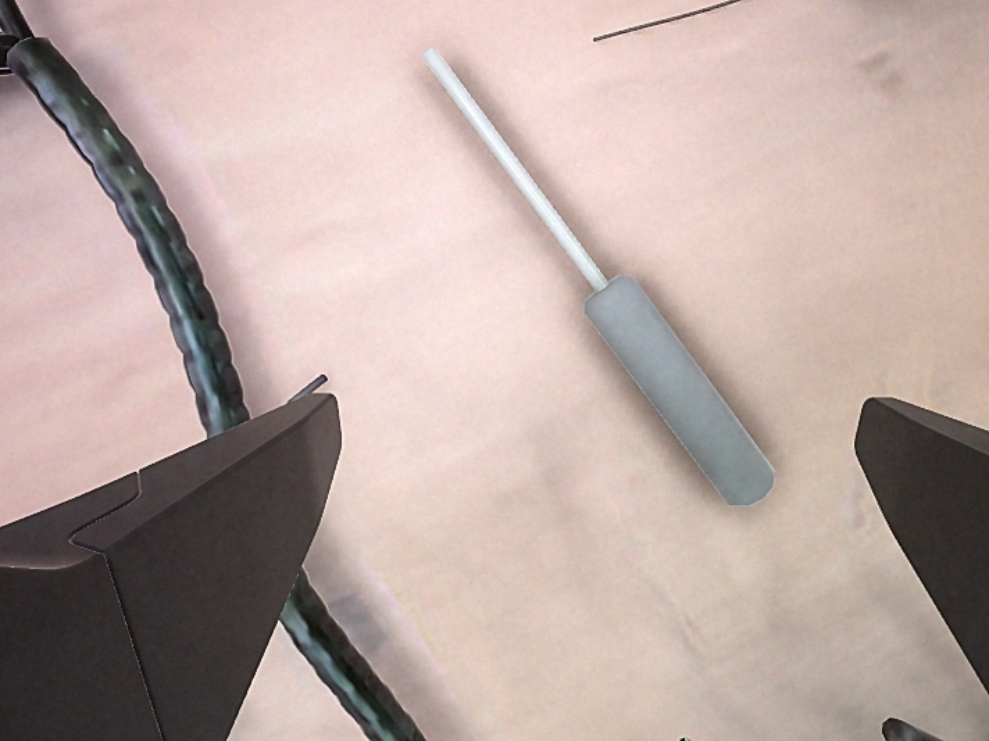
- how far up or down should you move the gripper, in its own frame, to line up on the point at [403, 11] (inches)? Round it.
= 3 up
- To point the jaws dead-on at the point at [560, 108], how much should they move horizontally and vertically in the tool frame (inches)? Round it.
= 0 left, 2 up
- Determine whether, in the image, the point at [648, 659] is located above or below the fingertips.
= below
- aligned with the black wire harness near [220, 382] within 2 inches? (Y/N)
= N
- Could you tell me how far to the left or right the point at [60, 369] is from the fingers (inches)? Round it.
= 6 left
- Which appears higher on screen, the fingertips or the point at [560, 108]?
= the point at [560, 108]
